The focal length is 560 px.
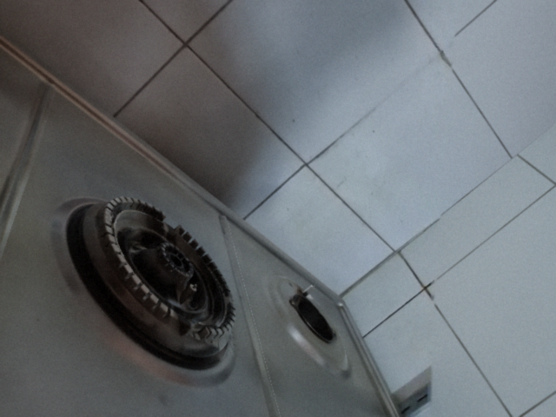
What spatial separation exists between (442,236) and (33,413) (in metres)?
0.604

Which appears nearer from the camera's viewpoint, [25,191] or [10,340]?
[10,340]

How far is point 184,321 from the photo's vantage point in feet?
1.160

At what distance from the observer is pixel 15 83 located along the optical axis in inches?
18.35

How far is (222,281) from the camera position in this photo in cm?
44.5

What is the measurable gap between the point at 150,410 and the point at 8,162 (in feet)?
0.635

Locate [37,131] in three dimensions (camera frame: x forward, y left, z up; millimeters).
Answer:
(438, 188, 60)

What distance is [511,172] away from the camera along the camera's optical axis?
73.7 centimetres

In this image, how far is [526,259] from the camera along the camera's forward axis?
2.123 feet

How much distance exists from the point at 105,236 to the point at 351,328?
0.440 m

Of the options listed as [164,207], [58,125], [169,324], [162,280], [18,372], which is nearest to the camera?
[18,372]

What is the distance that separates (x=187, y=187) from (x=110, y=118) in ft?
0.355

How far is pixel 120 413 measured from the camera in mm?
292

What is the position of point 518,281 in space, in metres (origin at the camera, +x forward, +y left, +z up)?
(0.639, -0.274, -0.083)

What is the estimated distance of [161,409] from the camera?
1.051 ft

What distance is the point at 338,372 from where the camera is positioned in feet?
1.922

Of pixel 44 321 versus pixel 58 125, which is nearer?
pixel 44 321

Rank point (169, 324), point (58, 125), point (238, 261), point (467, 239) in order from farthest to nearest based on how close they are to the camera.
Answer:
1. point (467, 239)
2. point (238, 261)
3. point (58, 125)
4. point (169, 324)

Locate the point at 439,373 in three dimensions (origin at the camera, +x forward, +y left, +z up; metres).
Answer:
(0.639, -0.184, -0.188)

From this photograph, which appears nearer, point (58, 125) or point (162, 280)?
point (162, 280)

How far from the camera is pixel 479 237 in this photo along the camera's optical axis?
711 mm

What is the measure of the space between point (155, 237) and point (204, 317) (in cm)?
7.3

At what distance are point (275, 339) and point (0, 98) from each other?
30.8 cm
